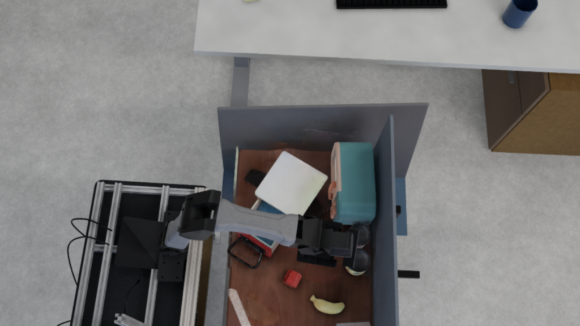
Can you measure the yellow banana at pixel (324, 306) to the teal toy microwave at pixel (354, 176)? (in feet) -> It comes to 1.2 feet.
please estimate depth for the point at (289, 193)
(in feet) -> Somewhere near 5.3 feet.
The teal toy microwave at pixel (354, 176) is how far from the camera? (in feet) -> Close to 5.3 feet.
How far from the desk mug at pixel (516, 19) is the drawer at pixel (267, 251)? (in feet) -> They're about 3.5 feet apart.
Would you say the drawer at pixel (267, 251) lies more than 7 feet from where the camera is? Reply YES or NO. -> NO.
